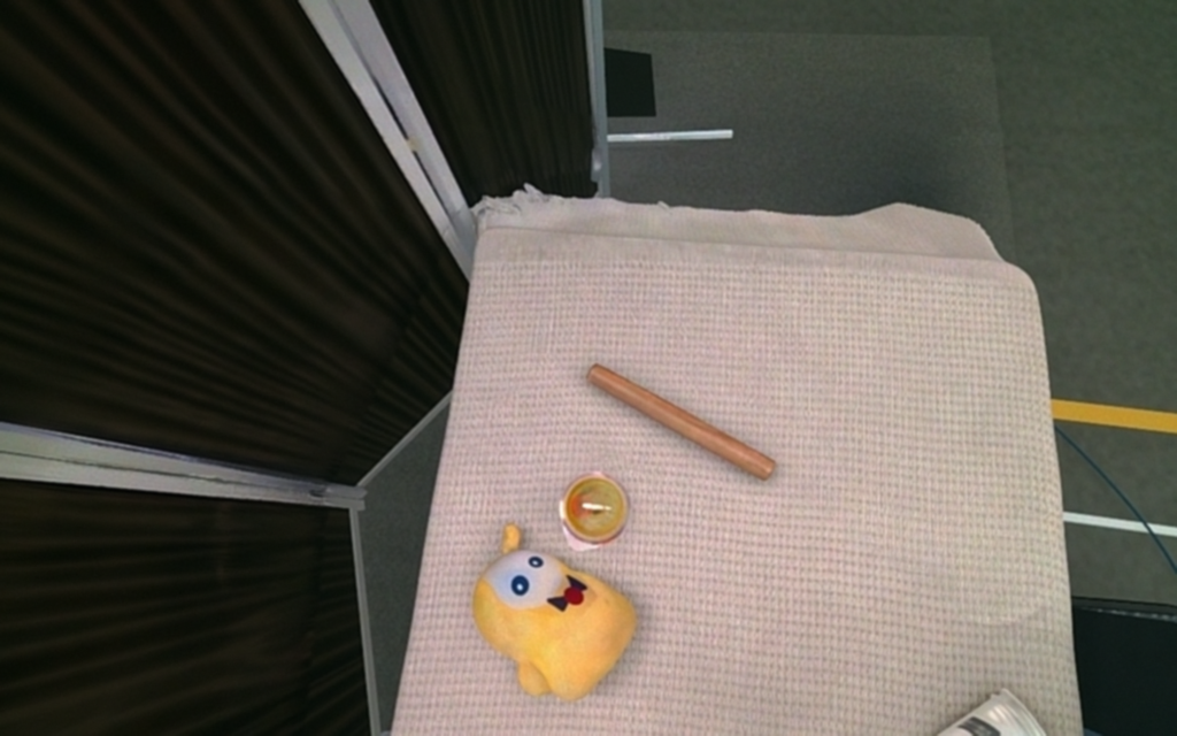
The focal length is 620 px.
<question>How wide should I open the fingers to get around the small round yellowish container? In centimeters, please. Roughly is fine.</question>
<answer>8 centimetres</answer>
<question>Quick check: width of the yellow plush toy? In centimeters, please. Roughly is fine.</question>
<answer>10 centimetres</answer>
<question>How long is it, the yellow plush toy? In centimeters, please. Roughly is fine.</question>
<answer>16 centimetres</answer>
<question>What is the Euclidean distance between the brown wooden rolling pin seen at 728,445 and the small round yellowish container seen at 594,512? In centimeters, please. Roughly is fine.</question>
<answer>17 centimetres</answer>
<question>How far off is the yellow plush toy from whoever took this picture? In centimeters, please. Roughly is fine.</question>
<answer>60 centimetres</answer>
